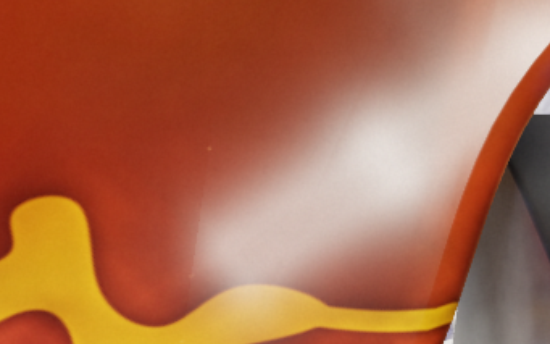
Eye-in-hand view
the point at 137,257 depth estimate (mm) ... 69
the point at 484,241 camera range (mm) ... 77
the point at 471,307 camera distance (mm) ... 80
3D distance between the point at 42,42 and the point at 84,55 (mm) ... 2
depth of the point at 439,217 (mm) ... 69
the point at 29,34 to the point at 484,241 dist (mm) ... 33
